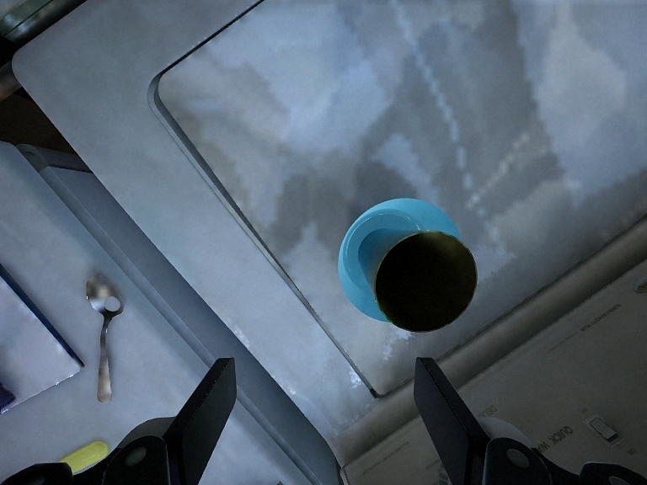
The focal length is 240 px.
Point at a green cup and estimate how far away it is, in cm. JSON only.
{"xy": [425, 286], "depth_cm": 22.1}
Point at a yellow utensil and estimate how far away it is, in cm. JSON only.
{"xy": [95, 452], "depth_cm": 27.4}
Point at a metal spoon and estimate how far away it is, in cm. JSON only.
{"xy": [94, 295], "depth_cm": 24.6}
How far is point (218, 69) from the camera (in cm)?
23.1
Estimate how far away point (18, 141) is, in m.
1.01
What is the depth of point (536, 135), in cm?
26.2
